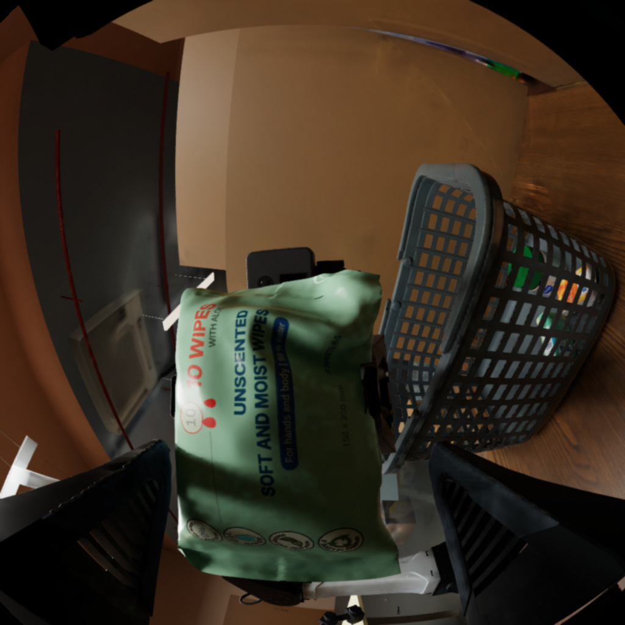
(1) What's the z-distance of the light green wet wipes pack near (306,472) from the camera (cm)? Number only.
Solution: 7.5
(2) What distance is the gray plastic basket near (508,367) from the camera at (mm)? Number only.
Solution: 283
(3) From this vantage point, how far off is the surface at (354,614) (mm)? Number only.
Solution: 770
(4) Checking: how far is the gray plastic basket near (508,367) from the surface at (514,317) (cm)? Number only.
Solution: 6.9
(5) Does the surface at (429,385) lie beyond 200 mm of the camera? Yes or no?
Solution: Yes
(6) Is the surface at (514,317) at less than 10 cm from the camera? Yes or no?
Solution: No
